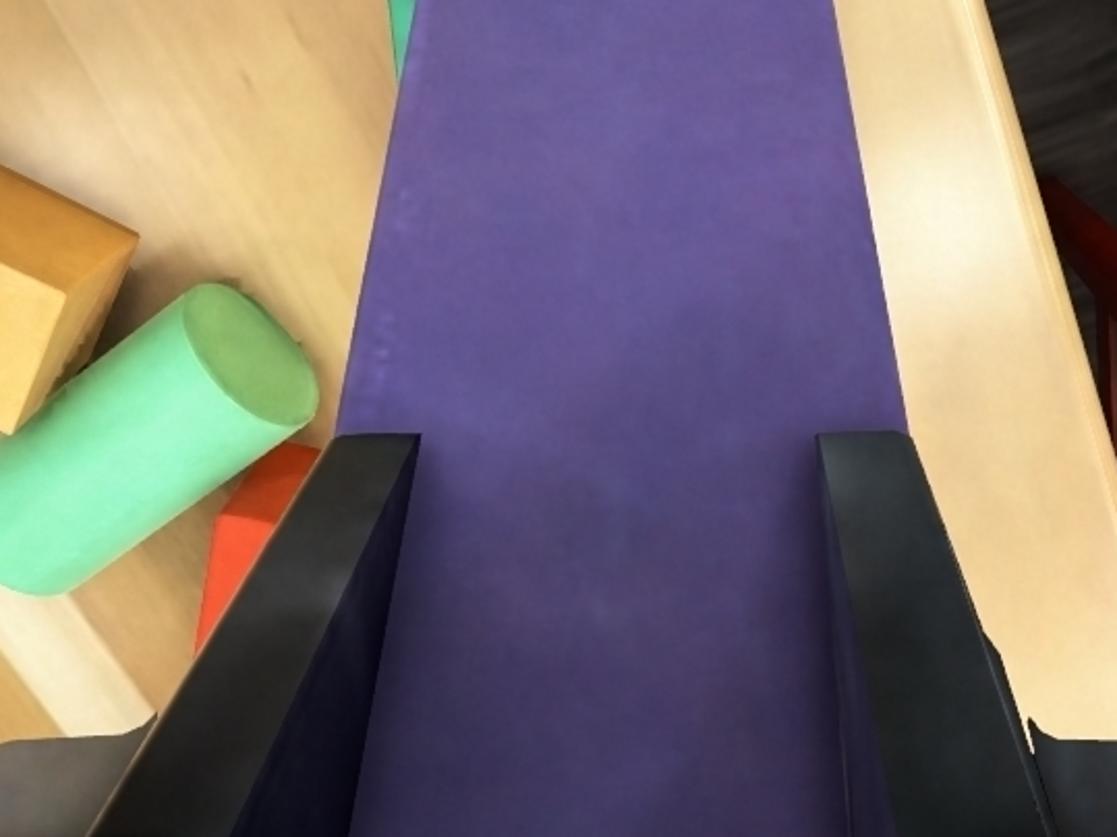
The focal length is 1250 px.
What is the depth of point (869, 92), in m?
0.271
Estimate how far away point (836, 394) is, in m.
0.083
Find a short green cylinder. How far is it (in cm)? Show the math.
Position in the image: (69, 473)
Endpoints: (76, 377), (179, 513)
Apparent span = sqrt((179 - 76)**2 + (513 - 377)**2) = 171 px
Real span ~ 3.7 cm
Distance = focal length * real span / apparent span = 1250 * 3.7 / 171 = 27.0 cm
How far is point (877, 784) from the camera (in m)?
0.054
